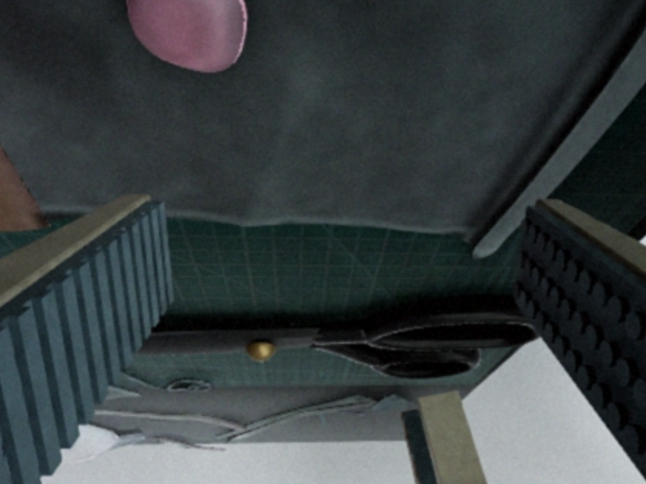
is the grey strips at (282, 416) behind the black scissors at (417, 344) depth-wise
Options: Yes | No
Yes
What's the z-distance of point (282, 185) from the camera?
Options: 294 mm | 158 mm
158 mm
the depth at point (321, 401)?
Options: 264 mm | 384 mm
384 mm
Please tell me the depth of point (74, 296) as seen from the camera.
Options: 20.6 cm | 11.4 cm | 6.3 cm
6.3 cm
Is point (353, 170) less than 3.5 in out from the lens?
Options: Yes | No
No
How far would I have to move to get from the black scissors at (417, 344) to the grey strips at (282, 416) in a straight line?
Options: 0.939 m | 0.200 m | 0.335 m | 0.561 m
0.200 m
